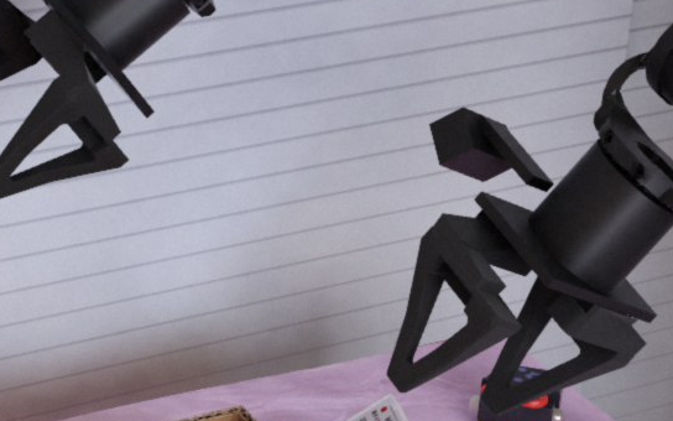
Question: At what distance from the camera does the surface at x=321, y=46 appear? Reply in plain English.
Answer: 1.75 metres from the camera.

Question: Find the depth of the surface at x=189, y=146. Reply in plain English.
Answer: Its depth is about 1.73 metres.

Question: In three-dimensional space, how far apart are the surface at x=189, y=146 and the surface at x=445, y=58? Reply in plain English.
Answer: roughly 0.21 metres

